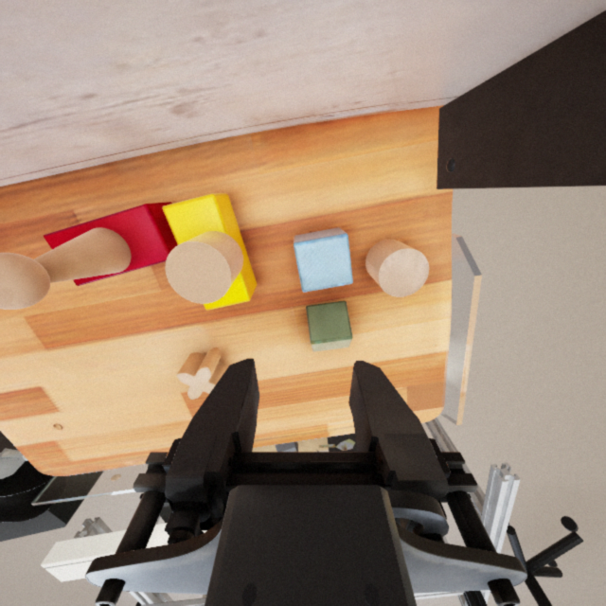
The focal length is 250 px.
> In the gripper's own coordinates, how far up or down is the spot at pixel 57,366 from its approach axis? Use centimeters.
down 5.5
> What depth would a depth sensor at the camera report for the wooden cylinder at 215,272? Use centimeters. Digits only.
11.1
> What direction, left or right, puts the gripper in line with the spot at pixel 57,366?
left
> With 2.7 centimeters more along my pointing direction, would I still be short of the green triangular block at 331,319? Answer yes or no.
yes
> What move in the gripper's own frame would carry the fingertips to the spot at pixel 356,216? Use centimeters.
right 3.3 / up 5.7 / forward 8.1
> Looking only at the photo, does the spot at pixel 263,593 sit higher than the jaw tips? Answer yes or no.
no
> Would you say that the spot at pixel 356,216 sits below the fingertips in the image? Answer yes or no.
no
